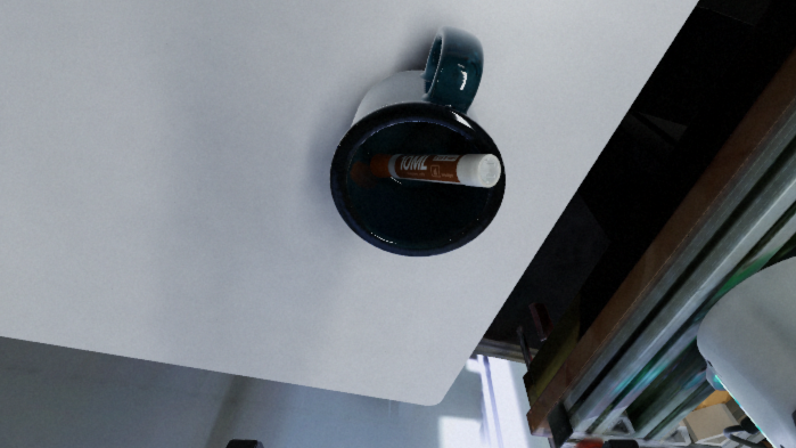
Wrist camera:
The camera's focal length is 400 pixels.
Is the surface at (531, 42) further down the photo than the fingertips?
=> no
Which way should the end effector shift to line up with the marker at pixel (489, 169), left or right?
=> right
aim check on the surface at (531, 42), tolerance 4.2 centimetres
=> no
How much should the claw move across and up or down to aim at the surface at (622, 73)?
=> 13.7 centimetres to the right / 5.3 centimetres up
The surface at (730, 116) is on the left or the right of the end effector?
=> right
